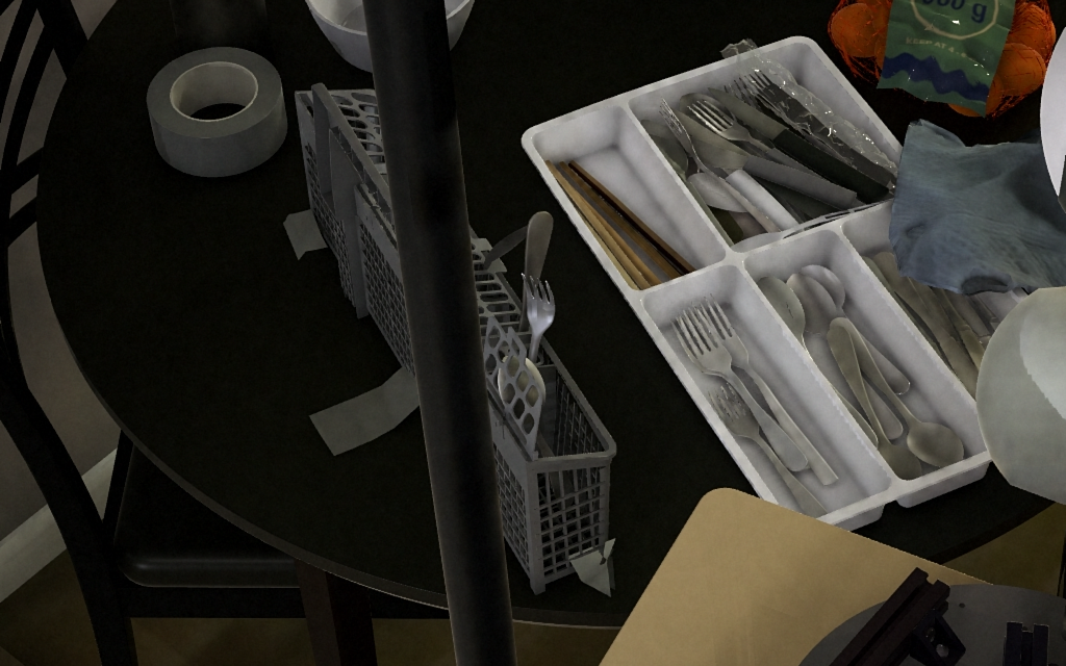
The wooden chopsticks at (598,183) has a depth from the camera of 2.1 m.
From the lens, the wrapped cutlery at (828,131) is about 2.1 m away.
